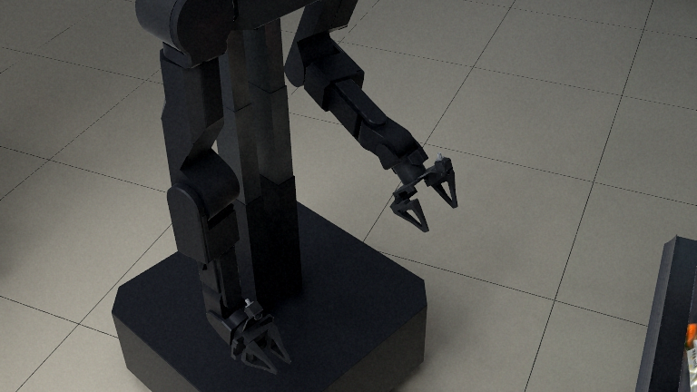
Question: How far does the point at (180,340) lie from the point of view of this shot (m)?
Answer: 1.91

Question: Who's farther from the camera here, the point at (119,242) or the point at (168,151)?
Answer: point at (119,242)

Question: Depth to the point at (475,216), please. (in m)
Answer: 2.62

Question: How distant is the point at (106,98) from the point at (180,340) (m)?
Answer: 1.60

Question: Quick one: depth of the point at (106,98) (m)?
Answer: 3.23

Question: Estimate depth: the point at (254,167). (in m)
Answer: 1.71

Question: How far into the scene is the point at (645,235), counting from the camera (m)?
Answer: 2.54

Question: I want to know how far the point at (475,216) is from the point at (254,167). (in m)
Answer: 1.10

